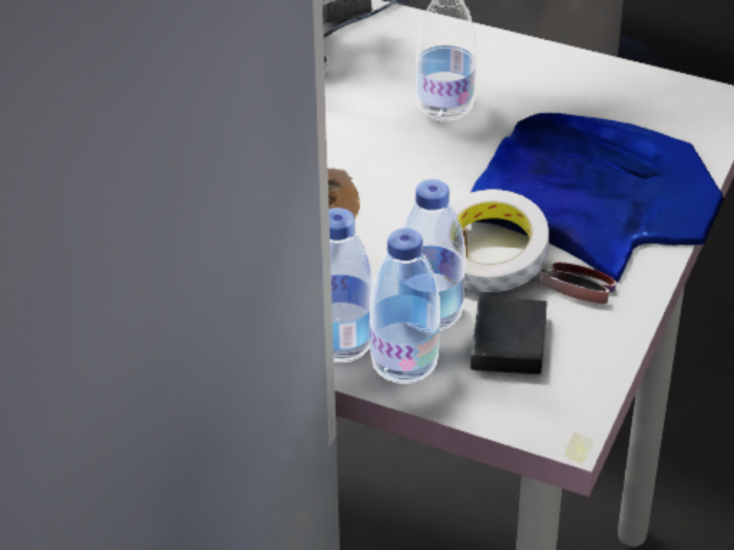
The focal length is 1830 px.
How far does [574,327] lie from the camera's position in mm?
1762

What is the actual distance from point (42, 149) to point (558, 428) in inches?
29.35

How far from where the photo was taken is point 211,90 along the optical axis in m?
1.25

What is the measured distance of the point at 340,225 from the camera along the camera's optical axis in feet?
5.36

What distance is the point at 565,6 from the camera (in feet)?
8.78

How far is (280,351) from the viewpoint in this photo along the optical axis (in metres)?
1.53

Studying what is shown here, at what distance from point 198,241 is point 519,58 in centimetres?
86.2

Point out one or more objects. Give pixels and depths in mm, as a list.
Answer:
- flat black block (521,348): 1713 mm
- white patterned tape roll (472,205): 1837 mm
- blue cloth (578,176): 1910 mm
- water bottle (403,348): 1667 mm

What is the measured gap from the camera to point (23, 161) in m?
1.03

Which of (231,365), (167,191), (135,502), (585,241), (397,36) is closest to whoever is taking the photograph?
(167,191)

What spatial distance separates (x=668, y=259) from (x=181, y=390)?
26.05 inches

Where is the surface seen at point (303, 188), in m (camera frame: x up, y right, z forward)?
(0.070, -0.051, 1.474)

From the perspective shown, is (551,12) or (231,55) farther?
(551,12)

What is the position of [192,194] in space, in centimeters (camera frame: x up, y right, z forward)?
(5.6, -12.1, 126.9)

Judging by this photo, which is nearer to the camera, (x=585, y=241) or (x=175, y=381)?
(x=175, y=381)

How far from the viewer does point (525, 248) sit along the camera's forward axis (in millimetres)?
1795

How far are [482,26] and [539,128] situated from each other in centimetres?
20.9

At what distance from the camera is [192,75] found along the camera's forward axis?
1216mm
